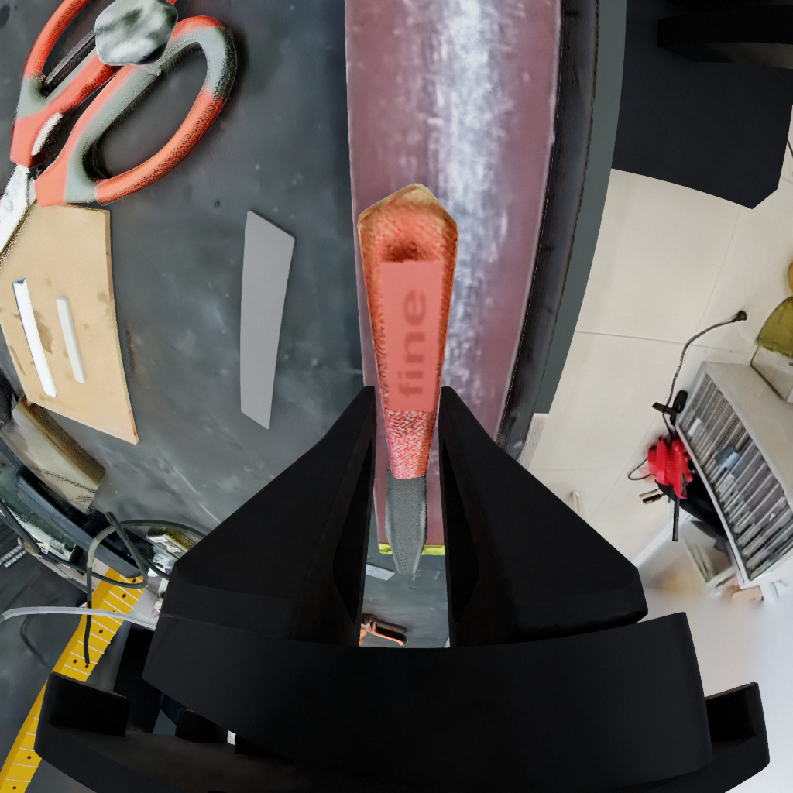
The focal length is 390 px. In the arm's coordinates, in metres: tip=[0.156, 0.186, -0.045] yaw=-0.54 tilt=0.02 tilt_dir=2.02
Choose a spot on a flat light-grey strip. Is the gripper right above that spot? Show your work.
Flat light-grey strip: pixel (262, 328)
Going straight down, the gripper lands at: (408, 364)
Error right in the picture ≈ -0.059 m
Error up in the picture ≈ -0.001 m
Picture right, in the arm's axes = (cos(yaw), sin(yaw)) = (cos(-0.54), sin(-0.54)) = (0.858, -0.514)
Picture up, in the arm's axes = (-sin(yaw), cos(yaw)) = (0.514, 0.858)
Move = error right · picture right + error up · picture up = -0.059 · (0.858, -0.514) + (-0.001) · (0.514, 0.858) = (-0.051, 0.029) m
Target = tip + move = (0.156, 0.186) + (-0.051, 0.029) = (0.105, 0.215) m
Distance to move = √((-0.051)² + 0.029²) = 0.059 m
Lined up (within 0.02 m)? 0.059 ≥ 0.02, so no
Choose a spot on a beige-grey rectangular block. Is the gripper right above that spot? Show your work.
Beige-grey rectangular block: pixel (47, 447)
Going straight down, the gripper lands at: (408, 364)
Error right in the picture ≈ -0.266 m
Error up in the picture ≈ -0.086 m
Picture right, in the arm's axes = (cos(yaw), sin(yaw)) = (cos(-0.54), sin(-0.54)) = (0.858, -0.514)
Picture up, in the arm's axes = (-sin(yaw), cos(yaw)) = (0.514, 0.858)
Move = error right · picture right + error up · picture up = -0.266 · (0.858, -0.514) + (-0.086) · (0.514, 0.858) = (-0.272, 0.063) m
Target = tip + move = (0.156, 0.186) + (-0.272, 0.063) = (-0.116, 0.249) m
Distance to move = √((-0.272)² + 0.063²) = 0.279 m
Lined up (within 0.02 m)? 0.279 ≥ 0.02, so no
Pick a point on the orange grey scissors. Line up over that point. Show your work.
Orange grey scissors: pixel (79, 156)
Going straight down, the gripper lands at: (408, 364)
Error right in the picture ≈ -0.117 m
Error up in the picture ≈ 0.084 m
Picture right, in the arm's axes = (cos(yaw), sin(yaw)) = (cos(-0.54), sin(-0.54)) = (0.858, -0.514)
Picture up, in the arm's axes = (-sin(yaw), cos(yaw)) = (0.514, 0.858)
Move = error right · picture right + error up · picture up = -0.117 · (0.858, -0.514) + 0.084 · (0.514, 0.858) = (-0.057, 0.132) m
Target = tip + move = (0.156, 0.186) + (-0.057, 0.132) = (0.099, 0.318) m
Distance to move = √((-0.057)² + 0.132²) = 0.144 m
Lined up already (within 0.02 m)? 0.144 ≥ 0.02, so no
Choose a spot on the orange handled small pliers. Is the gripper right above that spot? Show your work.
Orange handled small pliers: pixel (368, 618)
Going straight down, the gripper lands at: (408, 364)
Error right in the picture ≈ -0.043 m
Error up in the picture ≈ -0.372 m
Picture right, in the arm's axes = (cos(yaw), sin(yaw)) = (cos(-0.54), sin(-0.54)) = (0.858, -0.514)
Picture up, in the arm's axes = (-sin(yaw), cos(yaw)) = (0.514, 0.858)
Move = error right · picture right + error up · picture up = -0.043 · (0.858, -0.514) + (-0.372) · (0.514, 0.858) = (-0.228, -0.297) m
Target = tip + move = (0.156, 0.186) + (-0.228, -0.297) = (-0.072, -0.111) m
Distance to move = √((-0.228)² + (-0.297)²) = 0.374 m
Lined up (within 0.02 m)? 0.374 ≥ 0.02, so no
